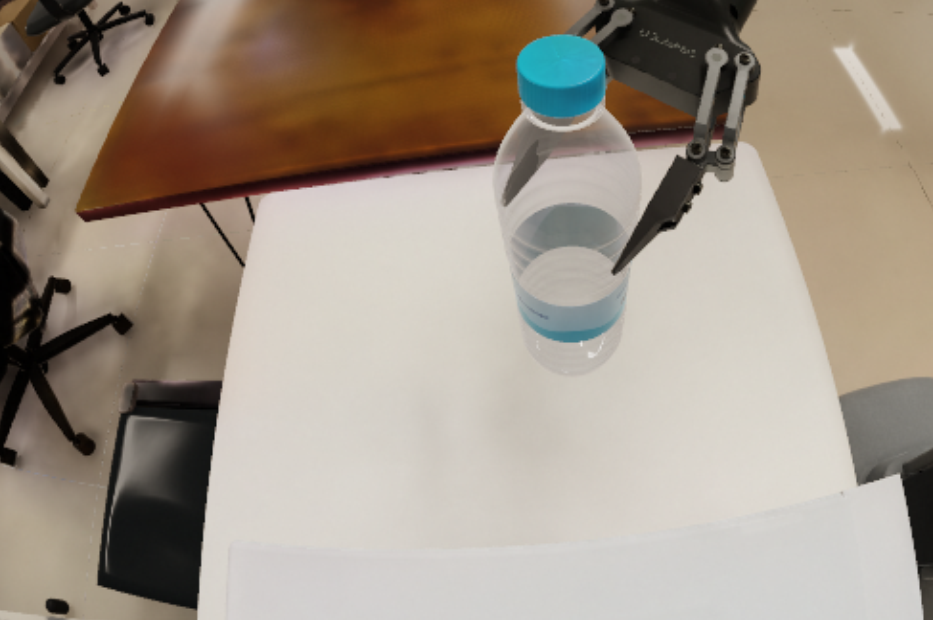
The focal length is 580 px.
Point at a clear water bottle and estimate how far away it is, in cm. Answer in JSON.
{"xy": [554, 221], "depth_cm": 22.3}
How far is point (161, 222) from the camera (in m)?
1.727
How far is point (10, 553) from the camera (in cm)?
111.7
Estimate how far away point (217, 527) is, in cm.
46.6
